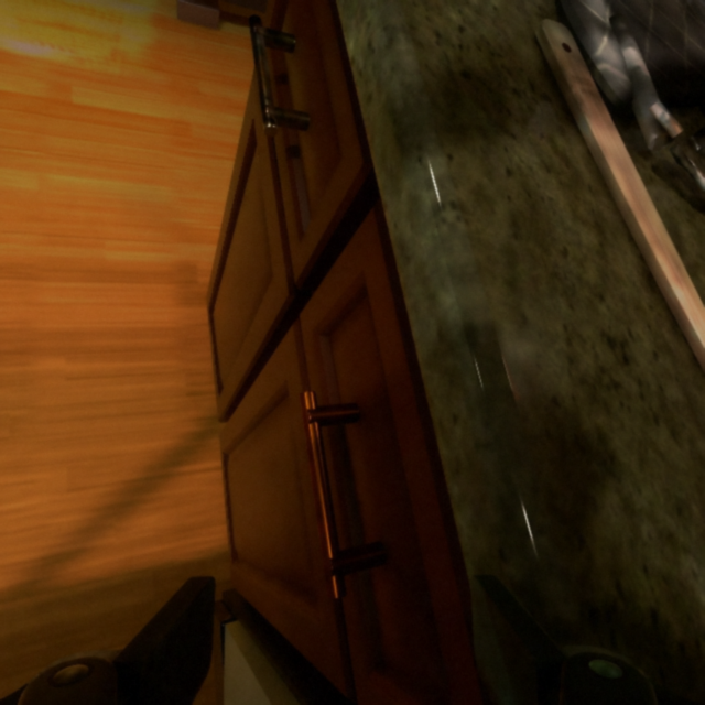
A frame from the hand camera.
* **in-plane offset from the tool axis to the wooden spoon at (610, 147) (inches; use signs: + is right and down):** 4.8, -6.7
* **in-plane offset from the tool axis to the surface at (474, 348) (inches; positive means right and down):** 1.6, -2.8
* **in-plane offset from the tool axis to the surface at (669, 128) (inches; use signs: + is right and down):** 5.9, -7.1
